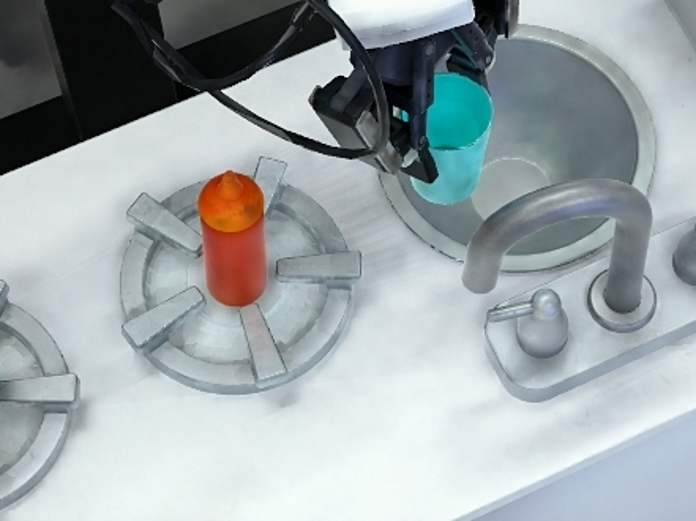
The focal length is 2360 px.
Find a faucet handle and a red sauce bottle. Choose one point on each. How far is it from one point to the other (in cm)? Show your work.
Faucet handle: pixel (540, 329), depth ≈ 127.2 cm
Red sauce bottle: pixel (231, 266), depth ≈ 127.3 cm
Difference in the image plane ≈ 17.0 cm
Depth difference = 127.3 − 127.2 = 0.1 cm
Total distance = √(difference in the image plane² + depth difference²) = √(17.0² + 0.1²) = 17.0 cm
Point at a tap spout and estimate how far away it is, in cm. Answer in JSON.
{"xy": [597, 196], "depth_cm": 118.0}
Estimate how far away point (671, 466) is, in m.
1.398
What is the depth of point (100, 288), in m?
1.331
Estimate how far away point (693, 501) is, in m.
1.483
